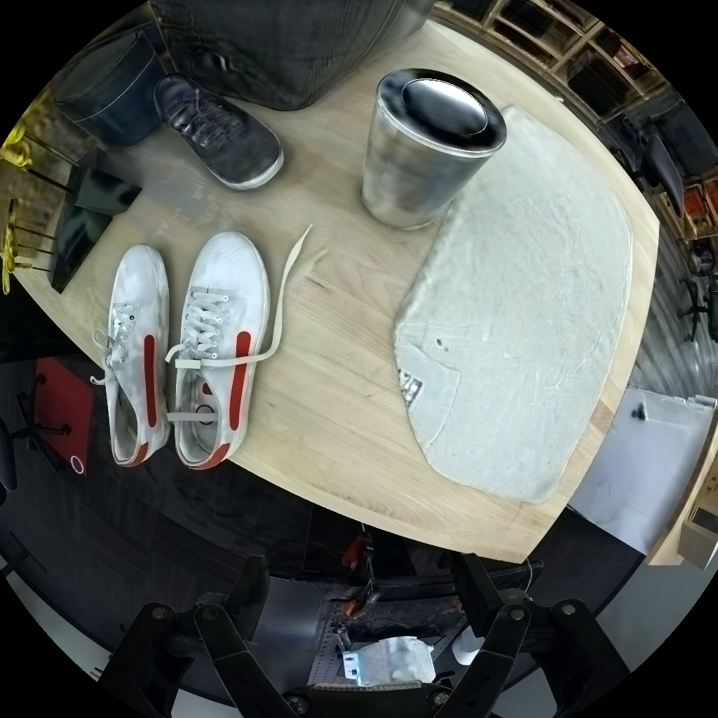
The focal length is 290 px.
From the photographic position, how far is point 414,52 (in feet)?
0.864

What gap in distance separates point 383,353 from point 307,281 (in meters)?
0.111

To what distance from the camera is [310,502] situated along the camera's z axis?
47.90 inches

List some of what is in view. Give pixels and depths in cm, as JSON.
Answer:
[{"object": "red clamp", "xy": [364, 550], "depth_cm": 41.2}, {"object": "dark sneaker", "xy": [219, 123], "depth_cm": 20.5}, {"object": "dark angular block", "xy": [73, 231], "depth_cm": 21.0}, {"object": "white red sneaker", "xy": [132, 362], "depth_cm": 21.6}, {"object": "silver metal cylinder", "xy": [404, 179], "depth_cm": 19.1}, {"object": "pale cloth", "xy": [504, 246], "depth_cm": 30.6}]

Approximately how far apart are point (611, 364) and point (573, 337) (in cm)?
12.2

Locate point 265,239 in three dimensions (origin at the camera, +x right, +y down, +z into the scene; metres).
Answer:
(-0.101, -0.129, 0.280)

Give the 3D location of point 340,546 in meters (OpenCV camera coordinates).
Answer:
(-0.080, 0.806, 1.050)

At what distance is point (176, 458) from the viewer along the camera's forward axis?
44.35 inches

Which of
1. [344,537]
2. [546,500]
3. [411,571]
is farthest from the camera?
[344,537]

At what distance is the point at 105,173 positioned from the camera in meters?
0.194

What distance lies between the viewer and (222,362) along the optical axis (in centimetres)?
23.0

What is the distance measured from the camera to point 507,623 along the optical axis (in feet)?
0.176

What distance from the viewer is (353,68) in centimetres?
23.4

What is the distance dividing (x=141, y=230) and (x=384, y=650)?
0.749m

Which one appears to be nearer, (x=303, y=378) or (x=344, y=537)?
(x=303, y=378)

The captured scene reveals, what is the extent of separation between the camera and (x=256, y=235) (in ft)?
0.912

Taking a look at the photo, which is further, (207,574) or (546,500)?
(207,574)

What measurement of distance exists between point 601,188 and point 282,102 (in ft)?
1.750
